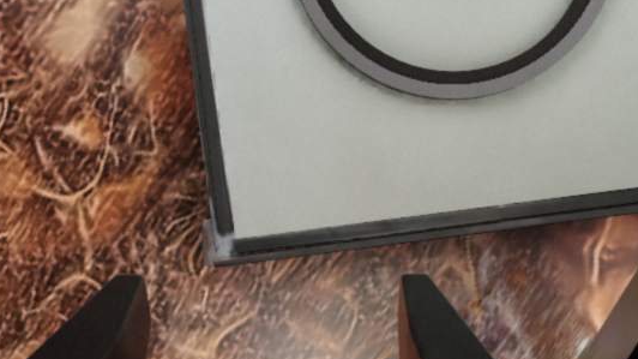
Distance from camera to the dark grey ring at (390, 73): does it exceed 14 cm? Yep
At what distance from the camera does the point at (235, 143) appear? Reply in plain English. It's about 22.9 cm away.
Please compare the point at (415, 281) and the point at (294, 237) and say which is nearer to the camera. Reply in plain English. The point at (415, 281) is nearer the lens.
